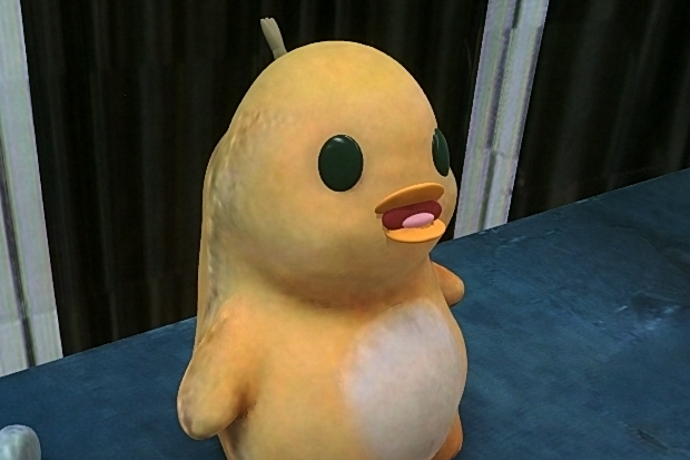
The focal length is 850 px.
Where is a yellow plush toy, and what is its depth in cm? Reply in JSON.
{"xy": [358, 360], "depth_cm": 31.9}
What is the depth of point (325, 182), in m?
0.289
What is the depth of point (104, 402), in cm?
44.7
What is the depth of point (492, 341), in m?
0.533
